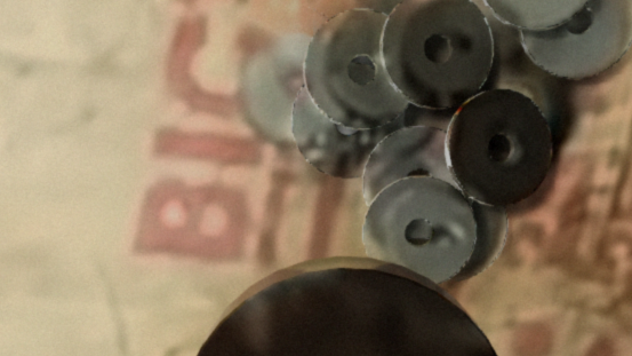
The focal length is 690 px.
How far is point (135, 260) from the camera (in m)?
0.177
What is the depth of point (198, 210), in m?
0.176
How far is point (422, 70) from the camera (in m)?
0.166
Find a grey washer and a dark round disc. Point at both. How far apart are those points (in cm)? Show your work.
Grey washer: at (348, 101), depth ≈ 16.7 cm
Dark round disc: at (327, 318), depth ≈ 9.0 cm
Gap across the image ≈ 4.6 cm
Depth gap = 16.7 - 9.0 = 7.7 cm
Distance = sqrt(gap across the image^2 + depth gap^2) = sqrt(4.6^2 + 7.7^2) = 9.0 cm
